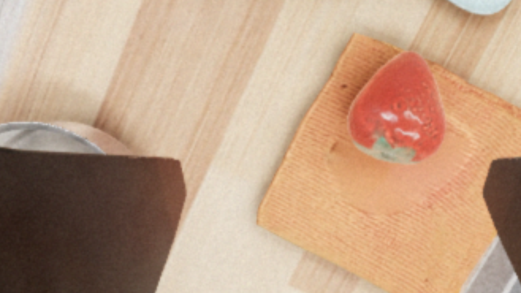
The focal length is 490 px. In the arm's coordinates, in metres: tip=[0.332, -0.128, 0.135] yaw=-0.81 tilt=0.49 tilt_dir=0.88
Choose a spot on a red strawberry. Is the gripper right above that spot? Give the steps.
Red strawberry: pixel (391, 132)
Going straight down, the gripper lands at: (338, 113)
Gap right in the picture ≈ 0.021 m
Gap up in the picture ≈ -0.002 m
Picture right, in the arm's axes = (cos(yaw), sin(yaw)) = (cos(-0.81), sin(-0.81)) = (0.689, -0.724)
Picture up, in the arm's axes = (-sin(yaw), cos(yaw)) = (0.724, 0.689)
Move = gap right × picture right + gap up × picture up = 0.021 × (0.689, -0.724) + (-0.002) × (0.724, 0.689) = (0.013, -0.017) m
Target = tip + move = (0.332, -0.128) + (0.013, -0.017) = (0.345, -0.145) m
Distance to move = √(0.013² + (-0.017)²) = 0.021 m
Lined up (within 0.02 m)? 0.021 ≥ 0.02, so no
